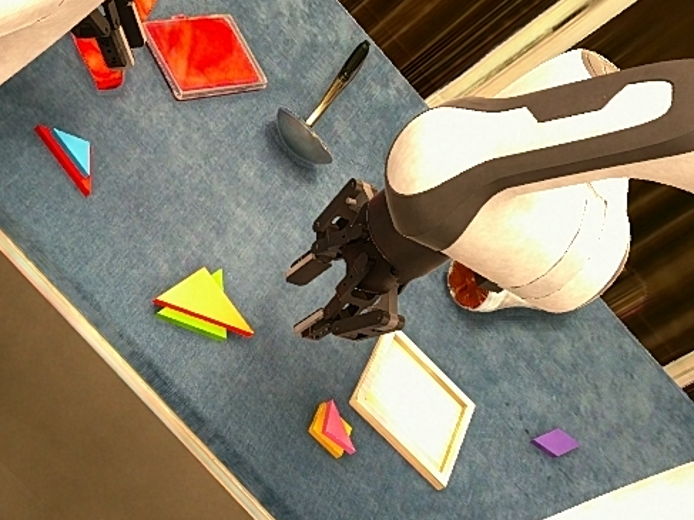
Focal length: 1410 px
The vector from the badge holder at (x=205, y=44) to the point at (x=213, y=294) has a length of 28.4 centimetres.
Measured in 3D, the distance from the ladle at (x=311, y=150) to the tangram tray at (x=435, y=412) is 26.9 centimetres.
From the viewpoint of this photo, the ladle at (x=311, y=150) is 131.0 centimetres away.
